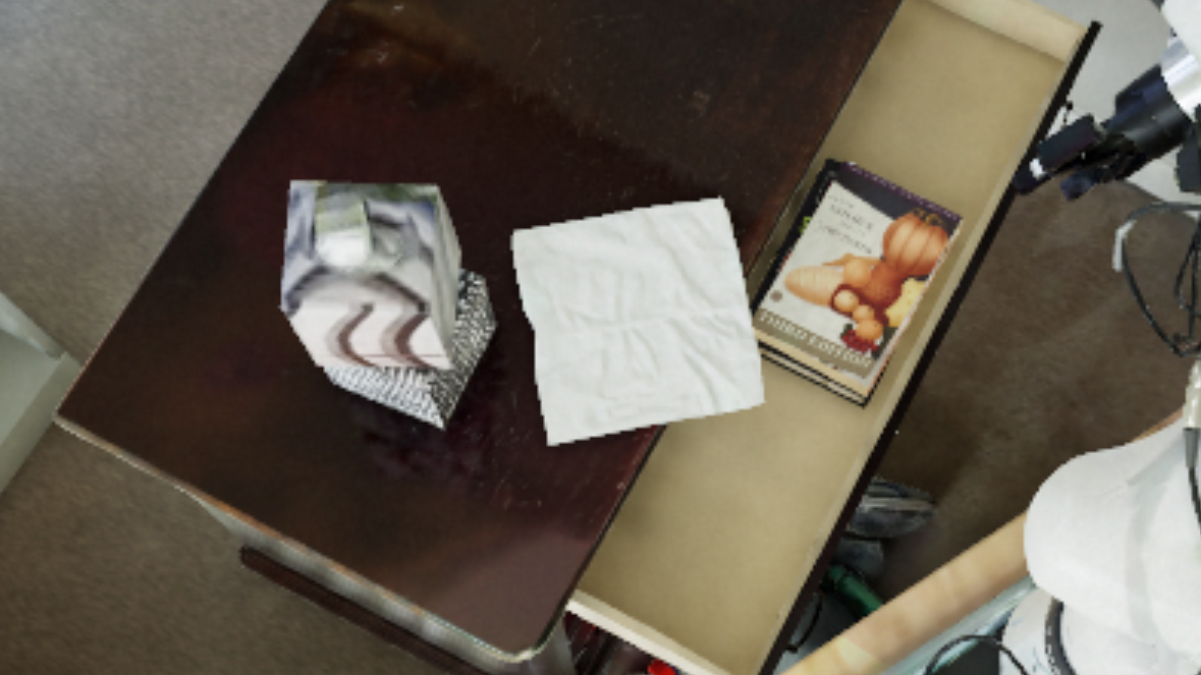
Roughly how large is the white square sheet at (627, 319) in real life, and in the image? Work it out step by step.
True size ≈ 19.7 cm
Opposite edges: (534, 337), (745, 298)
Size in the image = sqrt((745 - 534)^2 + (337 - 298)^2) = 215 px
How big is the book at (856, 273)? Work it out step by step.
True size ≈ 20.4 cm
Opposite edges: (807, 363), (903, 189)
Size in the image = sqrt((903 - 807)^2 + (363 - 189)^2) = 199 px
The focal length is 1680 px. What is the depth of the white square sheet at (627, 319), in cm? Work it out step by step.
Depth = focal length * true size / size in the image = 1680 * 19.7 / 215 = 153.9 cm
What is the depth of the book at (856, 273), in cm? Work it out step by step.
Depth = focal length * true size / size in the image = 1680 * 20.4 / 199 = 172.2 cm
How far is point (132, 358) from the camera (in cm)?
151.3
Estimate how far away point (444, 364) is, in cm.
138.2
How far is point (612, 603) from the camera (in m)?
1.60
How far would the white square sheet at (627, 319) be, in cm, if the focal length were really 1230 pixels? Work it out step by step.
Depth = focal length * true size / size in the image = 1230 * 19.7 / 215 = 112.7 cm
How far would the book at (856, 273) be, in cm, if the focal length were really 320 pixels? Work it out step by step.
Depth = focal length * true size / size in the image = 320 * 20.4 / 199 = 32.8 cm
